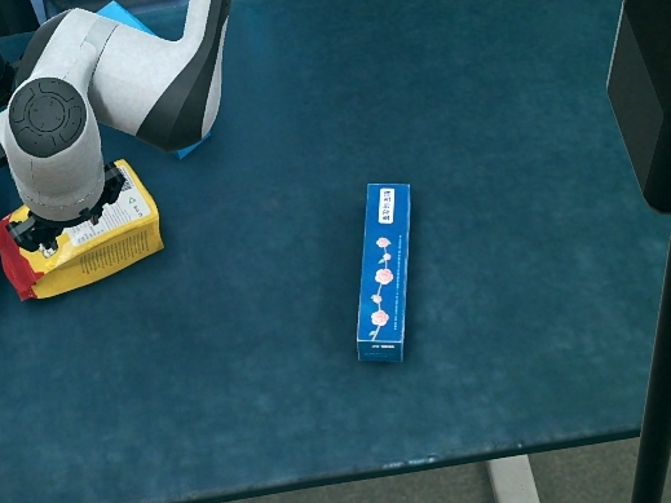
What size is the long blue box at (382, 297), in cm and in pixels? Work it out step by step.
Actual size: about 21.7 cm
Edge pixels: (379, 360), (388, 183)
Size in the image = sqrt((388 - 379)^2 + (360 - 183)^2) = 177 px
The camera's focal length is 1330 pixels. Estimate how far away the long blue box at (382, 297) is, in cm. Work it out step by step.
Depth = focal length * actual size / size in the image = 1330 * 21.7 / 177 = 163.1 cm
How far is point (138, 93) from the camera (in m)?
1.225
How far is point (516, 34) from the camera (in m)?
1.751
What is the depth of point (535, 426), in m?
1.473
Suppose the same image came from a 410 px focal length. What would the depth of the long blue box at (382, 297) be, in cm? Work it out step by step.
Depth = focal length * actual size / size in the image = 410 * 21.7 / 177 = 50.3 cm
